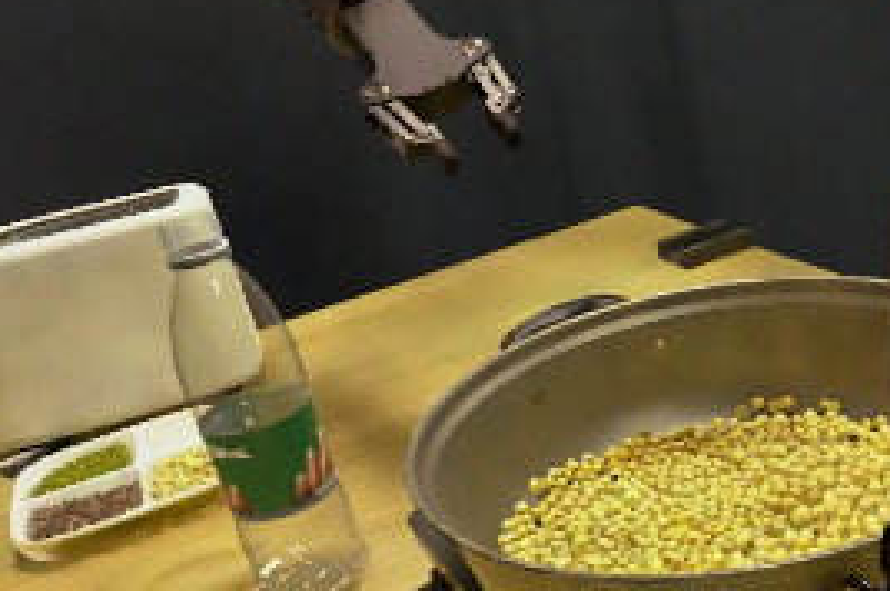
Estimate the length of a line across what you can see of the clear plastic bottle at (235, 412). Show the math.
True size ~ 6.3 cm
Edge pixels: (196, 427), (308, 387)
Size in pixels = sqrt((308 - 196)**2 + (427 - 387)**2) = 119 px
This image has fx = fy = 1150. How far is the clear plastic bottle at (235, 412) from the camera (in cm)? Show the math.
Depth = focal length * true size / size in pixels = 1150 * 6.3 / 119 = 60.9 cm
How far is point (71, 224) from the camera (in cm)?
98.1
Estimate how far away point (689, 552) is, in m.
0.526
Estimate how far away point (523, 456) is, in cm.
59.4
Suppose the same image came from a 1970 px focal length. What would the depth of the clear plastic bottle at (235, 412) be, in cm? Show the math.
Depth = focal length * true size / size in pixels = 1970 * 6.3 / 119 = 104.3 cm
